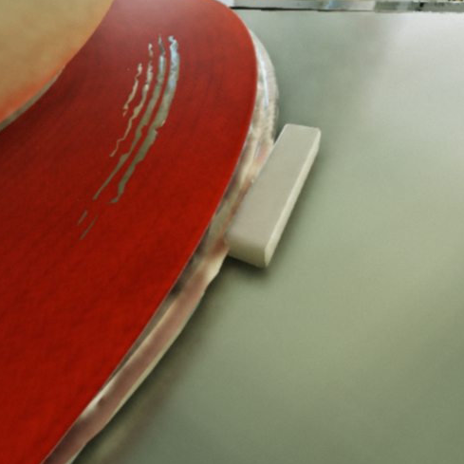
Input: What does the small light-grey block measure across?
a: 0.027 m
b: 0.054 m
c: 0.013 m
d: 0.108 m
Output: c
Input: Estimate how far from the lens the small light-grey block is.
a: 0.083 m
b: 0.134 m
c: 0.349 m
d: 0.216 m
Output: a
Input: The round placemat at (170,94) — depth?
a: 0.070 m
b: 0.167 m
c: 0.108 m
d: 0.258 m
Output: c
